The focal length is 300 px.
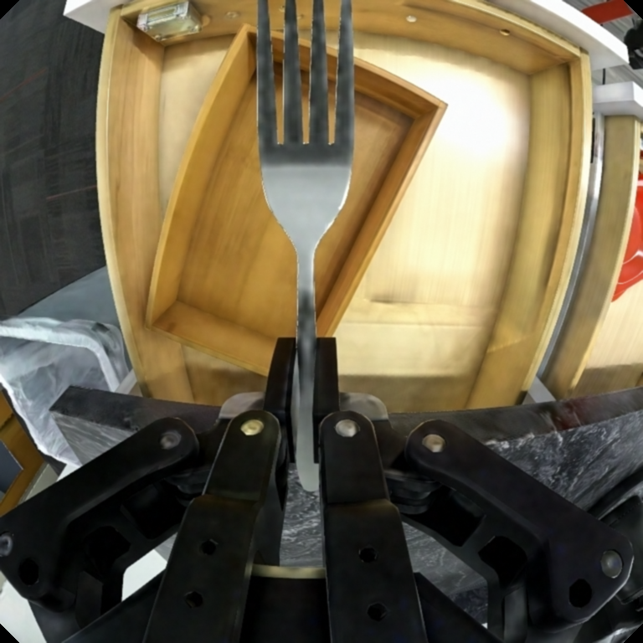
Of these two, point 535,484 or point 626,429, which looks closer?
point 535,484

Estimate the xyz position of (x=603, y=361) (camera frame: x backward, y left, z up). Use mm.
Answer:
(-336, -451, -64)

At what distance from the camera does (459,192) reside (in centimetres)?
24.4

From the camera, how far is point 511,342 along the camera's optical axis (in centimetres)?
27.1

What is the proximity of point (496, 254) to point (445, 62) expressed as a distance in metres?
0.196

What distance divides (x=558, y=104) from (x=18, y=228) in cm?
181.0

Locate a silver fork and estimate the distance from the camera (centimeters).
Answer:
(316, 168), 7.8 centimeters

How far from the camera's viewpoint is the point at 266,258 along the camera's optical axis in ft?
0.868

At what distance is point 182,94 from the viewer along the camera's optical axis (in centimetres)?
20.0

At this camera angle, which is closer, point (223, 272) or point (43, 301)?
point (223, 272)

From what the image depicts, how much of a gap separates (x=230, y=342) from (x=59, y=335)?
11.96 inches

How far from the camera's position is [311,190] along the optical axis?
0.080 metres

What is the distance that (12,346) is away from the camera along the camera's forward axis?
1.286ft

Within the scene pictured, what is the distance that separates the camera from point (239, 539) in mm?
35

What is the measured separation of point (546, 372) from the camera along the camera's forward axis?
0.291 m

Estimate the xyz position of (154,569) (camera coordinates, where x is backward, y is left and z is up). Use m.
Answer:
(-0.480, 0.403, -0.599)

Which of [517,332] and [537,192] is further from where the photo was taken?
[517,332]

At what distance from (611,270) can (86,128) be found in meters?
1.443
